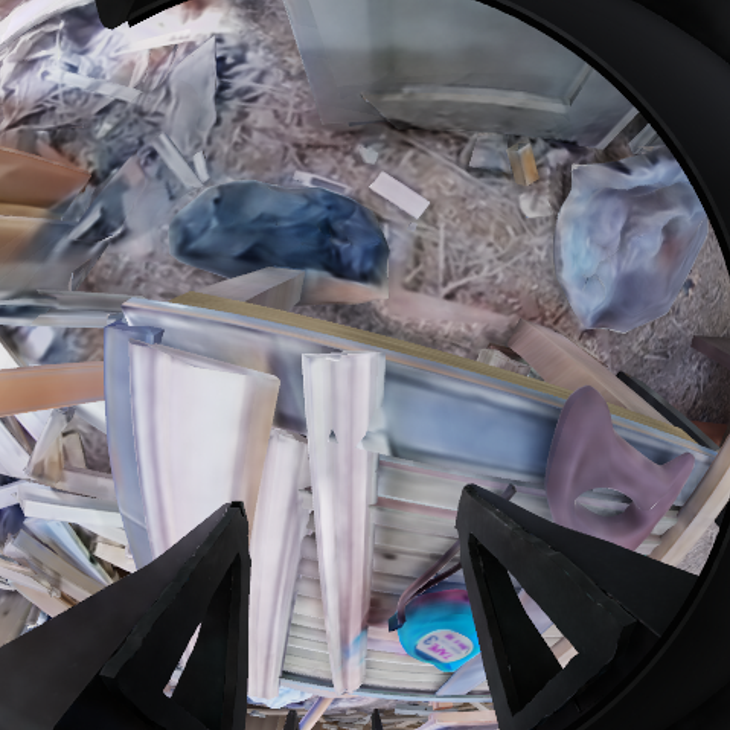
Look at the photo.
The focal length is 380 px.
The pinkish wood strip at <346, 537> and point <639, 217>: which of them is farther from the lens?
a. the pinkish wood strip at <346, 537>
b. point <639, 217>
b
Which is at less depth: point <326, 555> or the dark blue bag at <349, 238>?
a. point <326, 555>
b. the dark blue bag at <349, 238>
a
If you measured straight from the pinkish wood strip at <346, 537> to the crumpled plastic bag at <637, 261> with a ruler, what would you get?
a. 186.6 centimeters
b. 99.4 centimeters
c. 53.0 centimeters
c
How much distance separates the camera from the crumpled plastic bag at <637, 261>?
a. 14.8 centimeters
b. 25.3 centimeters
c. 8.7 centimeters
d. 43.3 centimeters
d
Which is the more faraway one, point <191, 525> or point <20, 240>?
a. point <20, 240>
b. point <191, 525>
a
